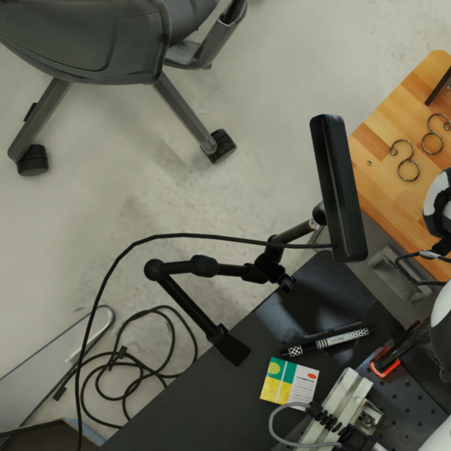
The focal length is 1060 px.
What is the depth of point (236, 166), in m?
2.263
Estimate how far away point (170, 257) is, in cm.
221.0
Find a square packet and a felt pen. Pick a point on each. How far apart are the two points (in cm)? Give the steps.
Square packet: pixel (295, 389), depth ≈ 145.1 cm
Felt pen: pixel (308, 348), depth ≈ 145.4 cm
Offset across the image ≈ 5.9 cm
Depth offset = 145.4 − 145.1 = 0.3 cm
Straight-line distance = √(offset across the image² + depth offset²) = √(5.9² + 0.3²) = 5.9 cm
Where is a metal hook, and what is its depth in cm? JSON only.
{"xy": [445, 128], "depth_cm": 170.9}
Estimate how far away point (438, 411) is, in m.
1.457
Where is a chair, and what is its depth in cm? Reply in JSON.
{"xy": [46, 36], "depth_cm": 169.4}
